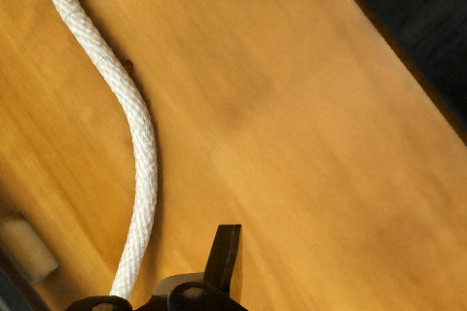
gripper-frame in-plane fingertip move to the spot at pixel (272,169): left by 33 mm, then down by 30 mm
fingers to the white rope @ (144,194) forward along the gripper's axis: 193 mm
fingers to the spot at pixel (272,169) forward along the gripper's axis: 165 mm
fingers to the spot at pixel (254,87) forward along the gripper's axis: 173 mm
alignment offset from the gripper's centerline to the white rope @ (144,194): left by 127 mm, then down by 58 mm
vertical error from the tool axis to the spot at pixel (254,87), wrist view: up by 22 mm
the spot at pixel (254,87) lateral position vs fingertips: left by 45 mm
